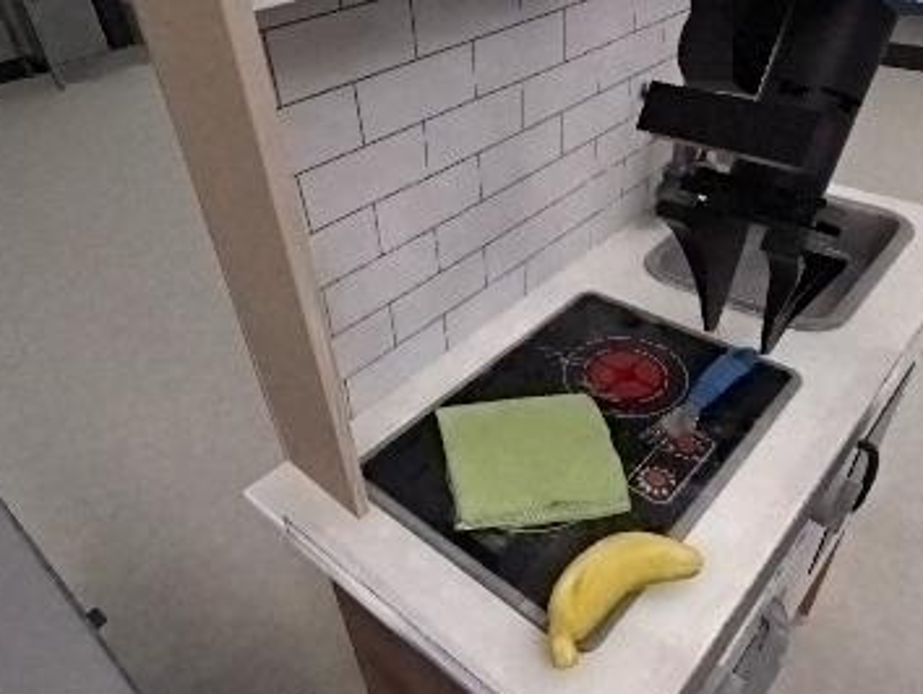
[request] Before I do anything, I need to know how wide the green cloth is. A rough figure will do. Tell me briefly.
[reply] About 11 centimeters across.
